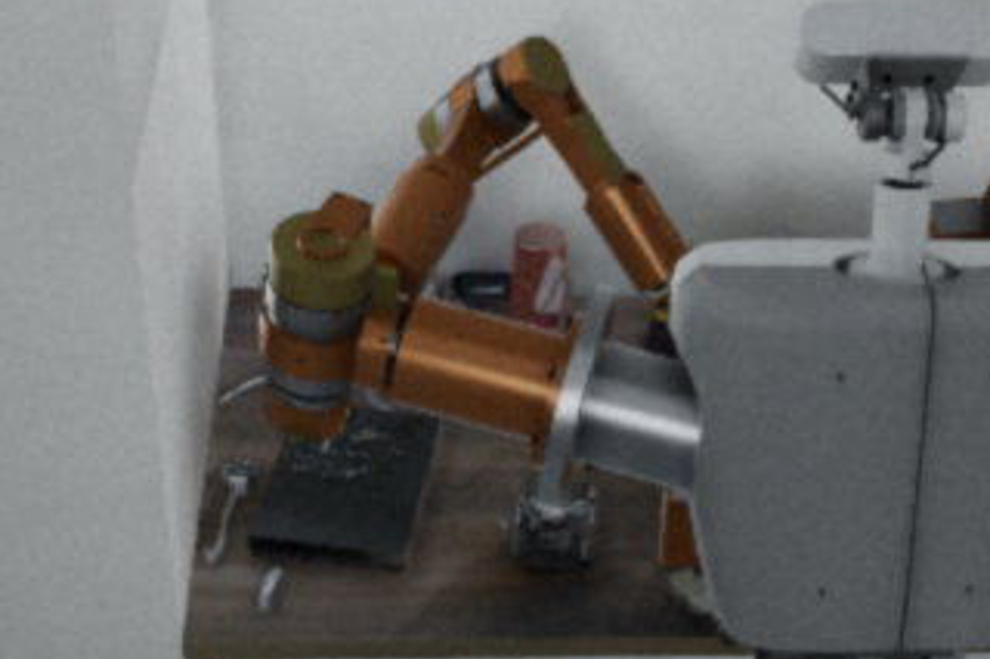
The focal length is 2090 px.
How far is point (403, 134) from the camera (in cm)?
236.4
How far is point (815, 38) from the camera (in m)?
1.436
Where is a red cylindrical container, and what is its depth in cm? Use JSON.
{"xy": [539, 295], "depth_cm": 239.9}
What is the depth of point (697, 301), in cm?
143.8
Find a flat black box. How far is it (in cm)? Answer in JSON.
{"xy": [385, 508], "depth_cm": 214.5}
